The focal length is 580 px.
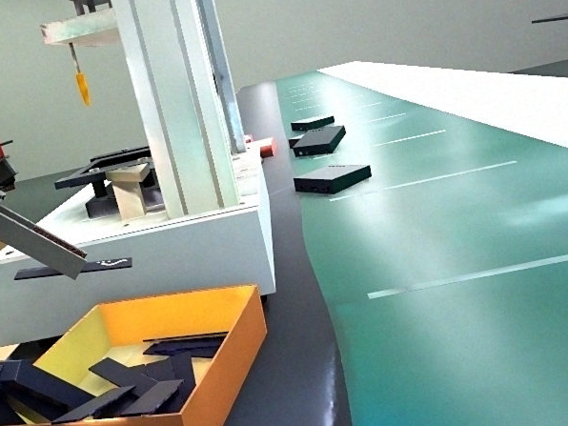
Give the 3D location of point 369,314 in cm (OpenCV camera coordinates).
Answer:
(8.6, 10.2, 60.1)

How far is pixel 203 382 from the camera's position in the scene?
429 mm

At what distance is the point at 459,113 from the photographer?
1642 millimetres

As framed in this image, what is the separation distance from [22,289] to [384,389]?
1.332ft

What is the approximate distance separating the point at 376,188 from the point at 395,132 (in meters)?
0.549

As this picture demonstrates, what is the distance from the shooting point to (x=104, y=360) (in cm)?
56.5

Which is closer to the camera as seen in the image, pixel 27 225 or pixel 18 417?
pixel 18 417

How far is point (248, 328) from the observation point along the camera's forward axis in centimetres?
54.3

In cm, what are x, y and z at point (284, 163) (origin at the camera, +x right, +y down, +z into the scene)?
(0.0, -12.7, 148.3)

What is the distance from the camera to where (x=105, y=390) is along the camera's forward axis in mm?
545

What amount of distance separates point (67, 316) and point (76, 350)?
0.079 meters

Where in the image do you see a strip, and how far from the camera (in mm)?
(149, 401), 427 mm

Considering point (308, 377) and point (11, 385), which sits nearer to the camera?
point (11, 385)

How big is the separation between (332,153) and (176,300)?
3.050 ft

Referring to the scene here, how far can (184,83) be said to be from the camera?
597mm

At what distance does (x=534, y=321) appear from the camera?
52.8cm

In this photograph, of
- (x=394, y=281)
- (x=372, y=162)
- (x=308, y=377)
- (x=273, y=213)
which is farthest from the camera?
(x=372, y=162)

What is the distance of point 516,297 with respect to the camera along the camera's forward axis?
57.5 centimetres
